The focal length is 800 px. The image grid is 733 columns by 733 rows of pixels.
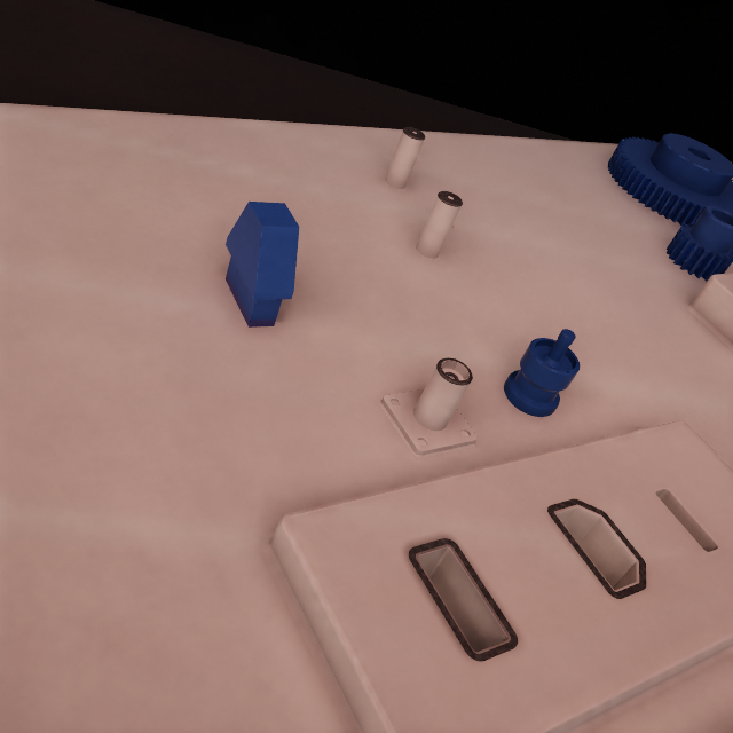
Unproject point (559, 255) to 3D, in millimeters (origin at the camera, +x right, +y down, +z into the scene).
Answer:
(65, -37, 269)

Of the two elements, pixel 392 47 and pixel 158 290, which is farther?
pixel 392 47

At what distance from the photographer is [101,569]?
0.131 m

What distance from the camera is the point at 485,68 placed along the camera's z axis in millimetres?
787

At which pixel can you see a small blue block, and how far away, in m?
[268,275], 0.180 m

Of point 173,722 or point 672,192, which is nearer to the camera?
point 173,722

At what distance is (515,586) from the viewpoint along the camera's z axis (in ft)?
0.475

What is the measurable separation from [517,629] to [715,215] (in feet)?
0.693

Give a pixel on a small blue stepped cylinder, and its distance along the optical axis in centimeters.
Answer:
[548, 379], 19.1 centimeters

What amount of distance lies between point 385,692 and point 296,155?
0.612 ft

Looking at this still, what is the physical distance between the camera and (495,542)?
0.151 meters

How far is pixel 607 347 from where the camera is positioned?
23.5 centimetres

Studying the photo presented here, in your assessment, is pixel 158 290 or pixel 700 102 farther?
pixel 700 102

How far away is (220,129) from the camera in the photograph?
10.18 inches

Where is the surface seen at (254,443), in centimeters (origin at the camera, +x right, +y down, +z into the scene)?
(-2.3, 1.6, 16.2)

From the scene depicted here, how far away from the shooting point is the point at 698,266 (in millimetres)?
291

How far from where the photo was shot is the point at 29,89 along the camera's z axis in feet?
0.824

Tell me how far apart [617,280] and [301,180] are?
111 mm

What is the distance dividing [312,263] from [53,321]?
0.073 metres
